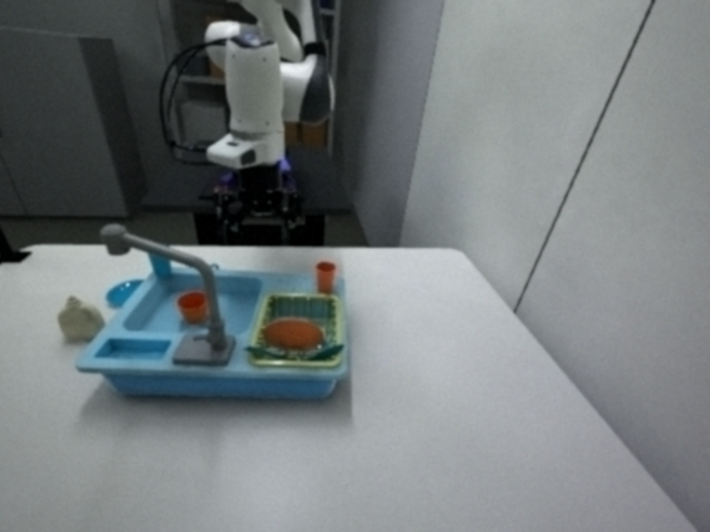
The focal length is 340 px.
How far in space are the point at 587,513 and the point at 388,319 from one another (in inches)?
17.48

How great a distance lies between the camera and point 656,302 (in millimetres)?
508

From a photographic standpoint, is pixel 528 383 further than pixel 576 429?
Yes

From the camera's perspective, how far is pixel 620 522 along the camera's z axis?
1.482 ft

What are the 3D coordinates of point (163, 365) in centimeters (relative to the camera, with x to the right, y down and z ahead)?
(-28.1, 14.6, 49.2)

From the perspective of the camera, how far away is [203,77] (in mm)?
2082

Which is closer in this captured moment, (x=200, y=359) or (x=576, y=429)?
(x=200, y=359)

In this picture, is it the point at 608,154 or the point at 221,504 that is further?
the point at 608,154

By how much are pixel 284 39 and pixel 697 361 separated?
1085 mm

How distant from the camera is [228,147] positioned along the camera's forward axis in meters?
0.531

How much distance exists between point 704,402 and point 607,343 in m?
0.149

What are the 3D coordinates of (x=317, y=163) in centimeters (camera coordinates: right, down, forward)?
(-16.0, -43.7, 142.3)

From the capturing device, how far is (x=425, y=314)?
31.16 inches

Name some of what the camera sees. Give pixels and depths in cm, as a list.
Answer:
- orange plate (293, 336): 52.3 cm
- light blue toy sink (185, 361): 49.2 cm
- orange cup (191, 303): 65.8 cm
- yellow dish rack (269, 296): 64.5 cm

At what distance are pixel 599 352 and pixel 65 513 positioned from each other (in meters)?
0.823

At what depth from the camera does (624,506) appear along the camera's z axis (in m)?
0.470

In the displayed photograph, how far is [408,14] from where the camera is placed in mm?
1597

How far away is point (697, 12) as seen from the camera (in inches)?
17.93
